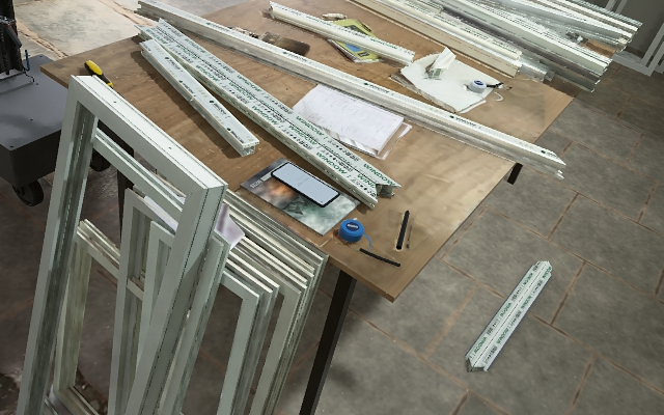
<question>Could you tell me how far apart the window sash at pixel (253, 300) and the long white profile at pixel (249, 47) really are?
1) 1.6 feet 2) 3.6 feet 3) 2.4 feet</question>
<answer>2)</answer>
<question>What depth does the camera see the window sash at pixel (253, 300) at?
1) 1.1 feet 2) 2.1 feet 3) 0.5 feet 4) 4.3 feet</question>
<answer>4)</answer>
<question>How far away does the long white profile at pixel (249, 47) sit from the point where this was shot?
1) 6.8 feet 2) 4.6 feet</question>
<answer>1)</answer>
<question>How far away does the spot at pixel (340, 310) sit from the point where this was shot?
1) 2.9 feet 2) 5.6 feet 3) 0.8 feet 4) 1.5 feet</question>
<answer>2)</answer>
<question>what is distance between the spot at pixel (86, 279) and the spot at pixel (423, 90)
1) 4.1 feet 2) 2.1 feet</question>
<answer>1)</answer>
<question>What's the camera's distance to the spot at pixel (423, 90)?
1) 1.5 feet 2) 6.9 feet 3) 3.2 feet</question>
<answer>2)</answer>
